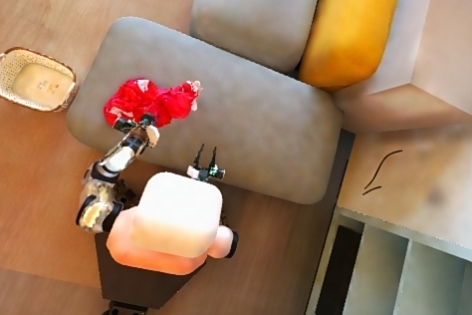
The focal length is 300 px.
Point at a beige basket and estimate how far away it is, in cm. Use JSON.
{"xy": [64, 86], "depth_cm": 146.3}
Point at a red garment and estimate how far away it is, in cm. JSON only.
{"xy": [167, 103], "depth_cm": 101.8}
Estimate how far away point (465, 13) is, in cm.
121.6
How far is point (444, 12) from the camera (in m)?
1.178
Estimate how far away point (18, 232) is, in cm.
134.8
